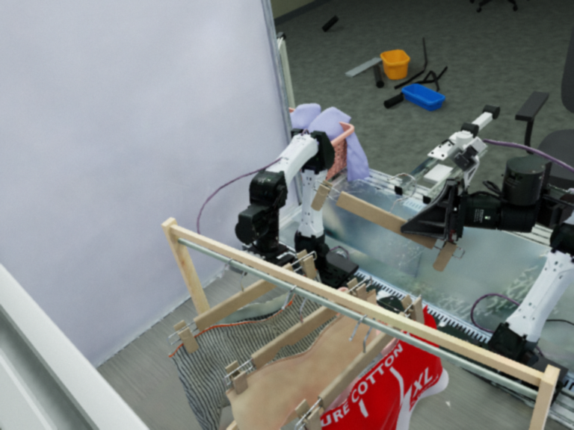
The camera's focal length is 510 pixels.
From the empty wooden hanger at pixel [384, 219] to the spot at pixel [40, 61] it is 80 cm.
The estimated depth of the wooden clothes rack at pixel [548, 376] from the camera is 52 cm.
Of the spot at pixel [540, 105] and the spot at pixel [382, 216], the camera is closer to the spot at pixel [382, 216].
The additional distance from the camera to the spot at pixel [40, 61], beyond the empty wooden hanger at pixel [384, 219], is 18 cm.
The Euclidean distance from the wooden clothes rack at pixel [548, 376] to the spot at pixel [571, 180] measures 196 cm.
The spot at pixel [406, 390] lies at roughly 83 cm from the camera.
